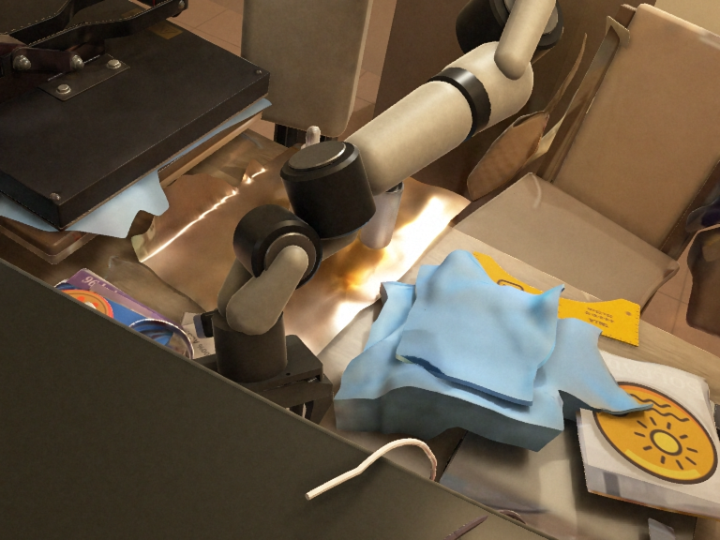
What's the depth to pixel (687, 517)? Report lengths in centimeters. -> Looks like 71.8 cm.
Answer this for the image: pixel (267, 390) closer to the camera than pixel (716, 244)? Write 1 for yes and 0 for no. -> 1
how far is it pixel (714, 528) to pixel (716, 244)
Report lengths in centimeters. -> Around 85.6 cm, point to point.
